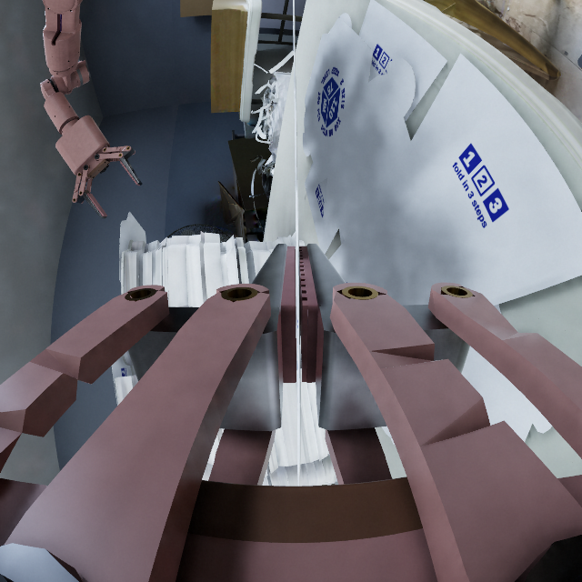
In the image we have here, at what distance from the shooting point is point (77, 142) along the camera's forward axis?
0.369 meters

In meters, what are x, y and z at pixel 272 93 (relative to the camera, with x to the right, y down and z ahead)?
(-0.075, -0.793, 0.963)

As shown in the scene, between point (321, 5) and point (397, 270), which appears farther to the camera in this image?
point (321, 5)

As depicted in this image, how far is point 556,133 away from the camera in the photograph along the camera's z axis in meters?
0.066

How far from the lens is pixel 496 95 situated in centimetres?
8.2

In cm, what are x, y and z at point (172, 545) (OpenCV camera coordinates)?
(-0.7, 1.6, 1.2)

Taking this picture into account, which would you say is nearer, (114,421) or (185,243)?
(114,421)

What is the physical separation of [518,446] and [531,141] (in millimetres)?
119

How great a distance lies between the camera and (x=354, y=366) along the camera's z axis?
45 mm

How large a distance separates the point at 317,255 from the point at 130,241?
0.414m

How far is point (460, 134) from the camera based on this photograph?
0.361ft

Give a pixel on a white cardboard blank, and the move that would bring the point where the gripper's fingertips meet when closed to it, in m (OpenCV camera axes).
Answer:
[395,41], offset (0.069, -0.163, 0.025)

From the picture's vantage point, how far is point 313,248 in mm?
99

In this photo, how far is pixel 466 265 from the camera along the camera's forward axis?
0.125 meters

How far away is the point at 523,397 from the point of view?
91 mm

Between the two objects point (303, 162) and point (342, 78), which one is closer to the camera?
point (342, 78)

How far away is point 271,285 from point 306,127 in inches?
13.45

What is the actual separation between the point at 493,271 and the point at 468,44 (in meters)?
0.130
